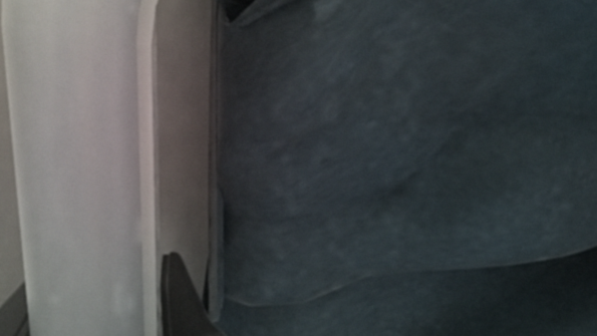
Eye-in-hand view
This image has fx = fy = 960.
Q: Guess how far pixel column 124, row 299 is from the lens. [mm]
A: 116 mm
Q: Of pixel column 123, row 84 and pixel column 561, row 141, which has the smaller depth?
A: Pixel column 123, row 84
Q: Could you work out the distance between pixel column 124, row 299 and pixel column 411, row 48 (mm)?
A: 81 mm
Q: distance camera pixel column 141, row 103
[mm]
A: 106 mm
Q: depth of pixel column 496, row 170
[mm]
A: 195 mm
